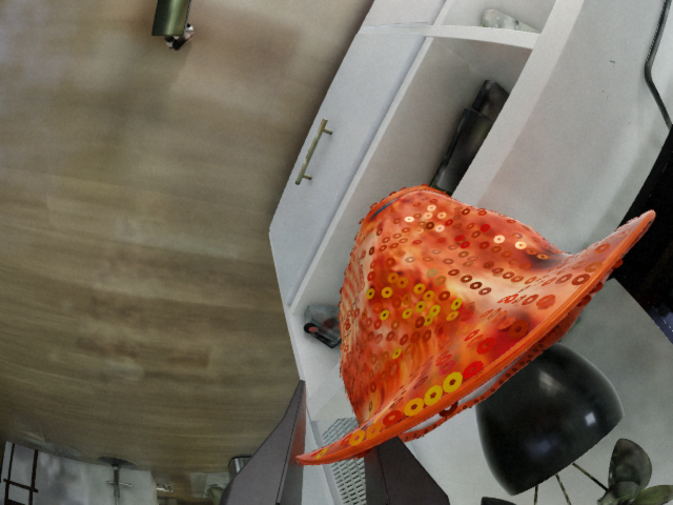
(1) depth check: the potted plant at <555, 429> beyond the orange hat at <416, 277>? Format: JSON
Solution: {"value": true}
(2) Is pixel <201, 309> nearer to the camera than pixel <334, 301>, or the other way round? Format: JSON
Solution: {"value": "pixel <334, 301>"}
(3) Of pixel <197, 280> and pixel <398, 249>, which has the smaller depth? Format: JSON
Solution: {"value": "pixel <398, 249>"}
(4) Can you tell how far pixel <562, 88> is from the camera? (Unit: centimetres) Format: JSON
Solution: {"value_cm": 18.7}
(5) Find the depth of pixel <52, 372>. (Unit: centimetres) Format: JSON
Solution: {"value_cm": 99.5}
